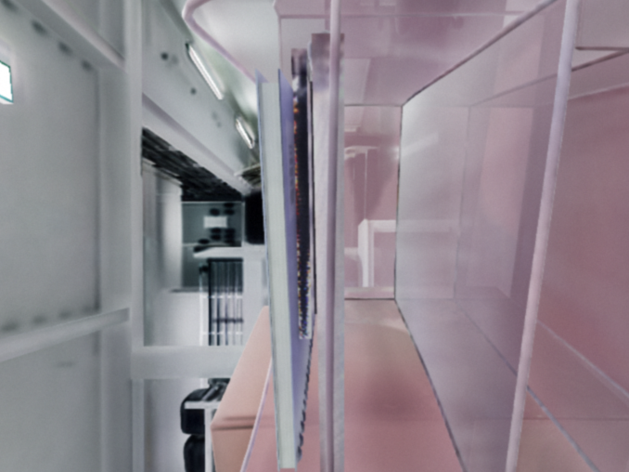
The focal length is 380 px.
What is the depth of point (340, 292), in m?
0.15
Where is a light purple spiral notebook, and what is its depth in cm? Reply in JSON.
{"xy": [277, 178], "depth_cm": 14.8}
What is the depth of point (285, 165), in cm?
15.0
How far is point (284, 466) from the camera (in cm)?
18.5
